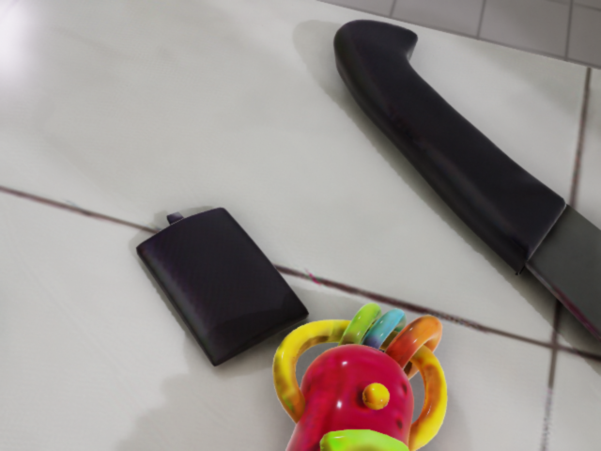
the spot at x=564, y=356 vs the red toy @ x=375, y=362 nearer camera	the red toy @ x=375, y=362
the red toy @ x=375, y=362–the large black handled knife @ x=502, y=187 distance	10.6 cm
Distance (the black cover @ x=243, y=308, the spot at x=335, y=66)	14.0 cm
